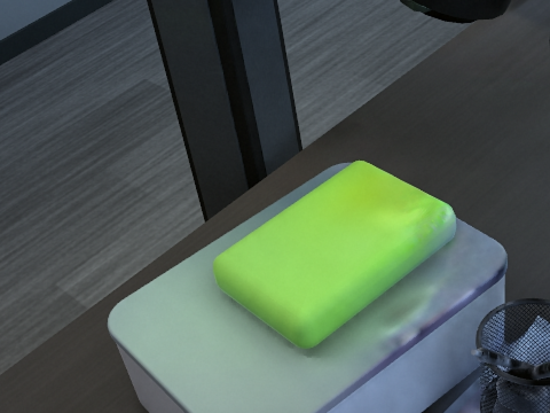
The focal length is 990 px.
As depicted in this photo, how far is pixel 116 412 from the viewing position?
930mm

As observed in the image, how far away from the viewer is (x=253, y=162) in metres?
1.20

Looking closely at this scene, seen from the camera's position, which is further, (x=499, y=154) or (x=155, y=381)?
(x=499, y=154)

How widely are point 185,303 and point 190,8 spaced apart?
0.36 meters

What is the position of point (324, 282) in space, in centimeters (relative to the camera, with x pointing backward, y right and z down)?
(-81.0, 4.1, 6.2)

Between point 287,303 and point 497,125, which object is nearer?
point 287,303

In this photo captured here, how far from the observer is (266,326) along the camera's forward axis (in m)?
0.84

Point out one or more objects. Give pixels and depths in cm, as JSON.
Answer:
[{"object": "black mesh pen holder", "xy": [513, 387], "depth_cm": 79.8}, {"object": "green block", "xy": [344, 216], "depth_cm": 87.1}]

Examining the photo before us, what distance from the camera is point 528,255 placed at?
100.4cm

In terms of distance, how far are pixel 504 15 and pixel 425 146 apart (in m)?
0.30

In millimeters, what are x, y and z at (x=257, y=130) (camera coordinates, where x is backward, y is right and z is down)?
(-1191, -21, -92)

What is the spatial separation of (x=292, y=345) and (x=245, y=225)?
0.17 metres

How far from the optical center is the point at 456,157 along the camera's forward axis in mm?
1141

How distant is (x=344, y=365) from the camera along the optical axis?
79.2cm

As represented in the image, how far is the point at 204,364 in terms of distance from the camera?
2.676ft

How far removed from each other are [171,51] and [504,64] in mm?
435

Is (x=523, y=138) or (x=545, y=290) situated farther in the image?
(x=523, y=138)

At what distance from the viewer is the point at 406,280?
2.800ft
